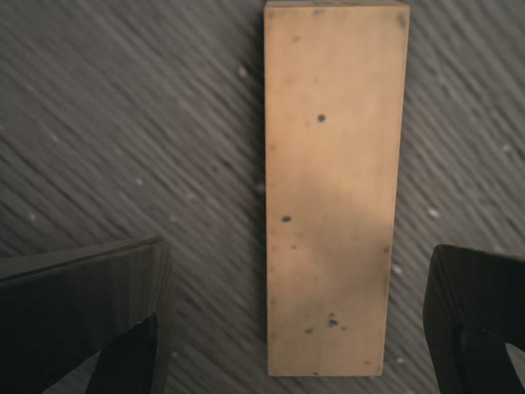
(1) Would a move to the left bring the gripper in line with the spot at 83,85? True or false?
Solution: true
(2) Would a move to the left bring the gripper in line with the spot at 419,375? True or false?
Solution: false
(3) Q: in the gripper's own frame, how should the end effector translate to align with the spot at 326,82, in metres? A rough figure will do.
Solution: right: 0.00 meters, up: 0.03 meters
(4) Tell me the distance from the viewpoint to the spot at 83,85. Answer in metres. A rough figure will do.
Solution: ~0.12 meters
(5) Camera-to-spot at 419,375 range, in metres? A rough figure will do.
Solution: ~0.14 meters
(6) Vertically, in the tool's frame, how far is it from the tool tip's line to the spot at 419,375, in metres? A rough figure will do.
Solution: down: 0.04 meters
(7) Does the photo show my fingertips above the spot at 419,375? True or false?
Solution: true
